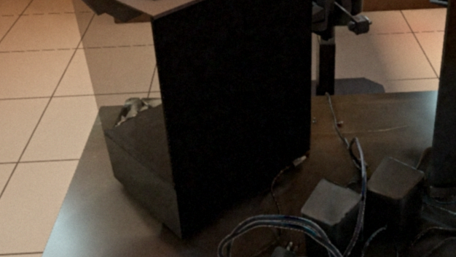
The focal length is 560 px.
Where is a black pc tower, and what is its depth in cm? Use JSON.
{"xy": [175, 65], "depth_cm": 71.5}
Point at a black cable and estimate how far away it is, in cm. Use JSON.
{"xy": [364, 167], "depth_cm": 75.6}
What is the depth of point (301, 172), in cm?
98.7
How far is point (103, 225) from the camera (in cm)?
89.6
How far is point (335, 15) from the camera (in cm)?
99.5
